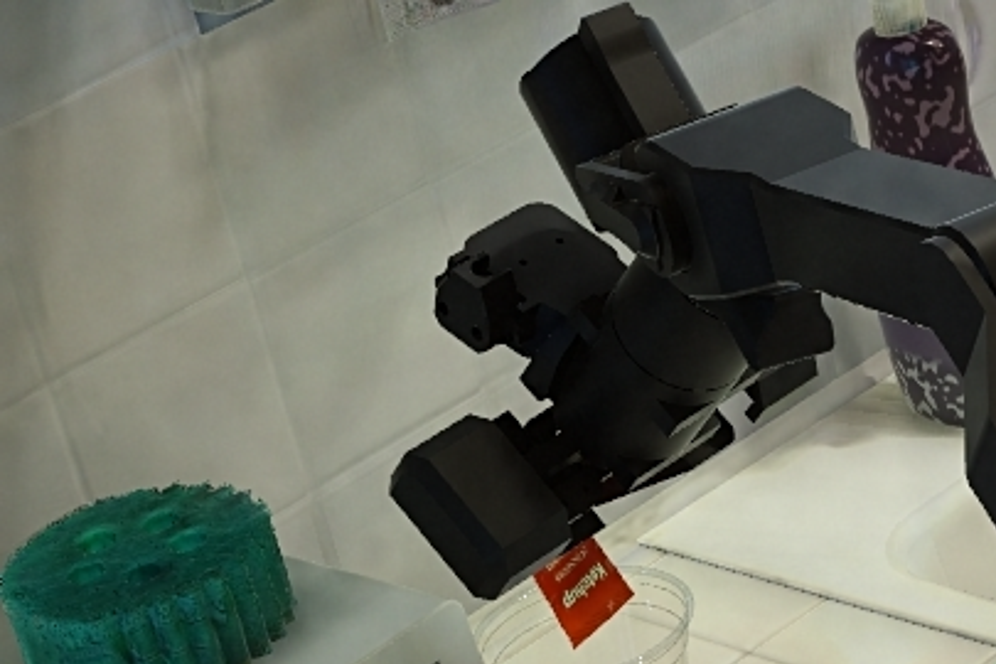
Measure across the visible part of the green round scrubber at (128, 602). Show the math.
Physical size ≈ 9.8 cm
Edge pixels: (17, 637), (282, 556)
Size in the image = sqrt((282 - 17)^2 + (637 - 556)^2) = 277 px
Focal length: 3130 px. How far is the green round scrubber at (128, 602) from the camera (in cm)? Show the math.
Depth = focal length * physical size / size in the image = 3130 * 9.8 / 277 = 110.7 cm
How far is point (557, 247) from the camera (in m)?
1.195
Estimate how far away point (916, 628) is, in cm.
144.6
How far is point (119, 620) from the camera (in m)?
1.092
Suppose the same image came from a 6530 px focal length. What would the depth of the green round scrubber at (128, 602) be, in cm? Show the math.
Depth = focal length * physical size / size in the image = 6530 * 9.8 / 277 = 231.0 cm
